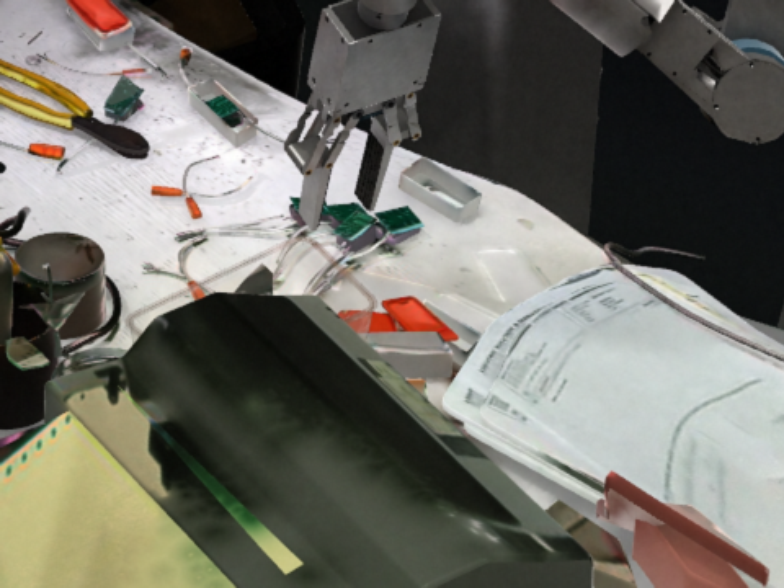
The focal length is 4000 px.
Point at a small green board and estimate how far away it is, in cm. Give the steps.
Position in the image: (113, 106)
Opposite edges: (114, 119), (137, 85)
Size in pixels = sqrt((137 - 114)^2 + (119 - 85)^2) = 41 px
Real size ≈ 3.4 cm
Depth = focal length * real size / size in pixels = 4000 * 3.4 / 41 = 331.7 cm
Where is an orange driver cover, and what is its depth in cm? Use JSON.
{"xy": [402, 314], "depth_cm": 308.0}
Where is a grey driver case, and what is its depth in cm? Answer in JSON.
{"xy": [214, 121], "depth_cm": 330.5}
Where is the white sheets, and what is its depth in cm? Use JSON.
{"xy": [481, 379], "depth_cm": 300.9}
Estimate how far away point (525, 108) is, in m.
3.426
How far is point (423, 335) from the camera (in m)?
3.052
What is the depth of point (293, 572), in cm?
268.9
